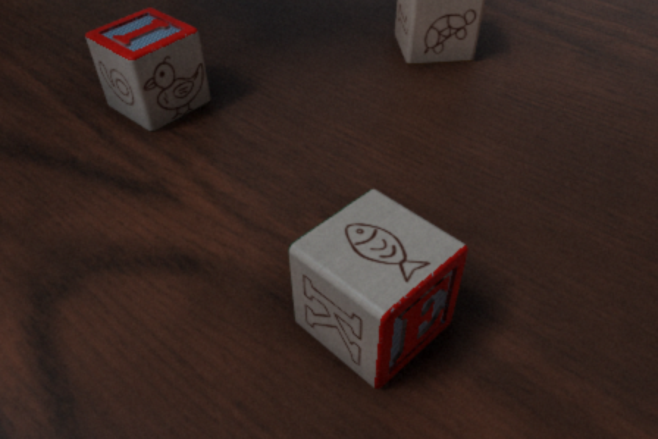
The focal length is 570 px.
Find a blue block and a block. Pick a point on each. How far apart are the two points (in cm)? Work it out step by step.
Blue block: pixel (456, 5), depth ≈ 23.1 cm
Block: pixel (395, 306), depth ≈ 12.0 cm
Gap across the image ≈ 12.0 cm
Depth gap = 23.1 − 12.0 = 11.1 cm
Straight-line distance = √(gap across the image² + depth gap²) = √(12.0² + 11.1²) = 16.3 cm
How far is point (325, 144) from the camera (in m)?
0.210
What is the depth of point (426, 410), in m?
0.136
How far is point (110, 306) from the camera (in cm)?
16.0
